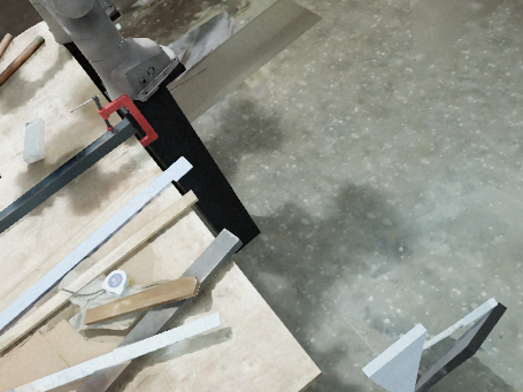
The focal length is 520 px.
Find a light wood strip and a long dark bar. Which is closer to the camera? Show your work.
Light wood strip: at (153, 228), depth ≈ 121.2 cm
Long dark bar: at (9, 215), depth ≈ 134.8 cm
Depths: 121.2 < 134.8
Answer: light wood strip
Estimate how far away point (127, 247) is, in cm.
120.7
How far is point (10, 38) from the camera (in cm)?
178.4
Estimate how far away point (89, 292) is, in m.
1.18
